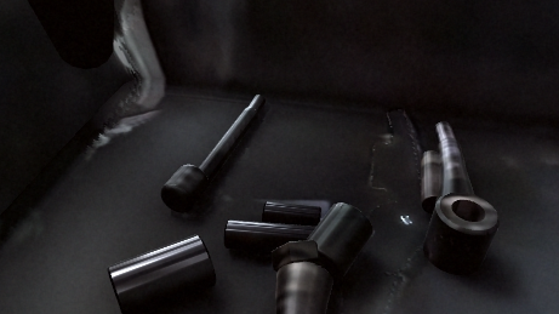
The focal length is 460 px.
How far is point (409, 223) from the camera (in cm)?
15.8
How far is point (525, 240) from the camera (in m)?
0.154
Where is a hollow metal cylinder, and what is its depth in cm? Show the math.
Position in the image: (166, 274)
Edge pixels: (115, 294), (210, 260)
Apparent size = √((210 - 115)² + (294 - 260)²) = 101 px
Actual size ≈ 2.5 cm
Distance = focal length × actual size / apparent size = 460 × 2.5 / 101 = 11.4 cm
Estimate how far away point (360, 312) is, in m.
0.129
